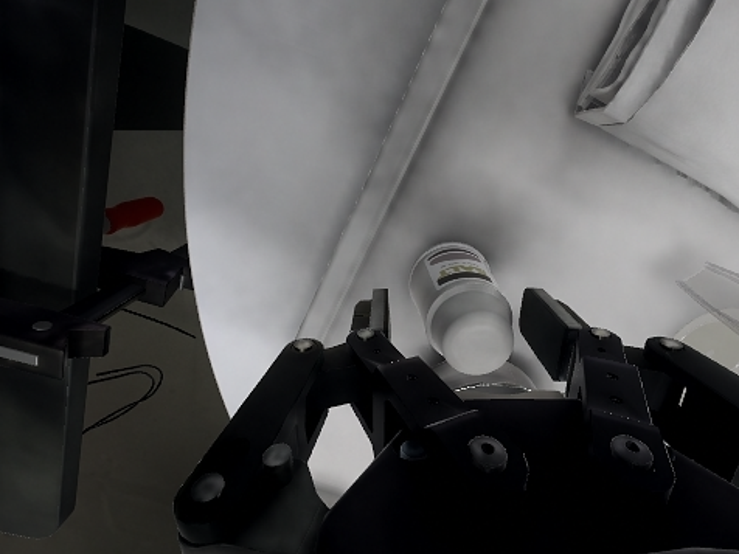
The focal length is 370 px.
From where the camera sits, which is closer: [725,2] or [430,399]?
[430,399]

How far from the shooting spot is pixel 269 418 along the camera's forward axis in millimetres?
85

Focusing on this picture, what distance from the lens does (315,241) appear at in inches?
8.13

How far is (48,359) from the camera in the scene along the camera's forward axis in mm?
174

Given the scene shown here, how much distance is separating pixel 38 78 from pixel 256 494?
20.6cm

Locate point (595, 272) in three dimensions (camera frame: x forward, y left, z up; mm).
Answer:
(203, -127, 2)

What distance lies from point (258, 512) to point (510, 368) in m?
0.175

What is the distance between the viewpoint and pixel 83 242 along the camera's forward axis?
20.4 centimetres

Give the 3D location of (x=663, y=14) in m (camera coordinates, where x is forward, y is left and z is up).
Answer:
(0.133, -0.109, 0.097)

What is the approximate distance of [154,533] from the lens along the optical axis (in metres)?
1.384

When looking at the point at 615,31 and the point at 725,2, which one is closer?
the point at 725,2

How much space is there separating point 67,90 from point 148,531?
1.693 meters

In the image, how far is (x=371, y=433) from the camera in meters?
0.106

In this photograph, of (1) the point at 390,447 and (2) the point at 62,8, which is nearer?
(1) the point at 390,447

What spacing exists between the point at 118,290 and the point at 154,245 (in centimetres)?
85.6

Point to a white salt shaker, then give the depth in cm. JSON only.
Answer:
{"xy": [464, 309], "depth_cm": 14.3}

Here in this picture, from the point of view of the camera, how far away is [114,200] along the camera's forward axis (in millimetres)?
950

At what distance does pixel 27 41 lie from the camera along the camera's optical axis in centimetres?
16.9
